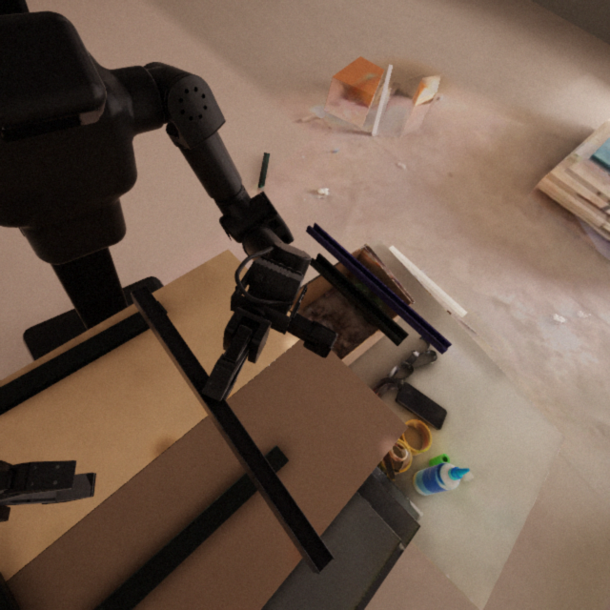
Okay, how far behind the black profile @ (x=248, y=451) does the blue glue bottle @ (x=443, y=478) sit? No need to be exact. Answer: approximately 16 inches
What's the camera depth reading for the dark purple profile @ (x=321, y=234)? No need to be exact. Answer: approximately 46 inches
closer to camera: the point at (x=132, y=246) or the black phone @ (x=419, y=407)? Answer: the black phone @ (x=419, y=407)
